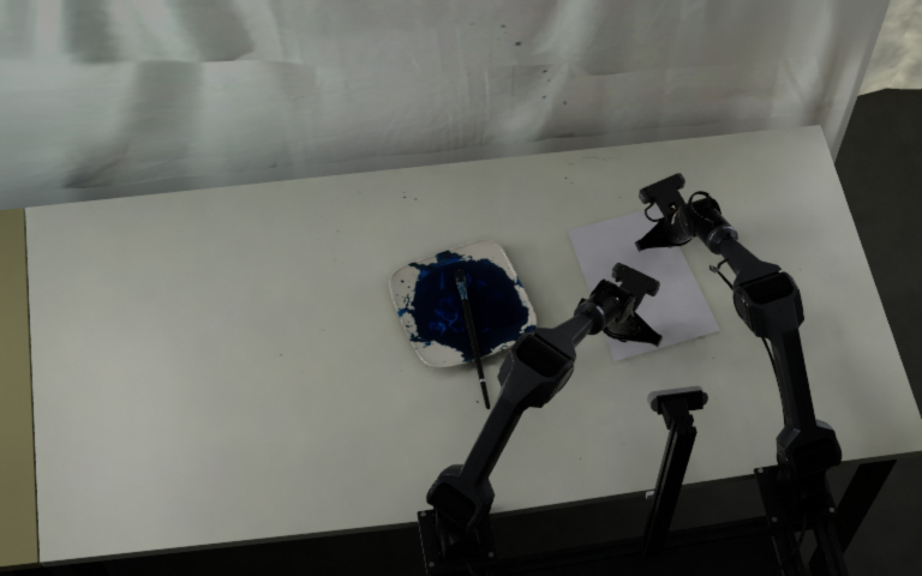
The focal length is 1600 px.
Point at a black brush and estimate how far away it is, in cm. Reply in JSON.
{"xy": [474, 345], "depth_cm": 296.4}
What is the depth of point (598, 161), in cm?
320.4
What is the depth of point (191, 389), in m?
2.959
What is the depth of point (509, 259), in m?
3.092
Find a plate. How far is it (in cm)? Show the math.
Location: (508, 318)
Endpoints: (403, 327), (520, 283)
Size in the image = √((520 − 403)² + (327 − 283)²) = 125 px
Actual size ≈ 24.0 cm
Distance = focal length × actual size / size in the image = 1600 × 24.0 / 125 = 307.2 cm
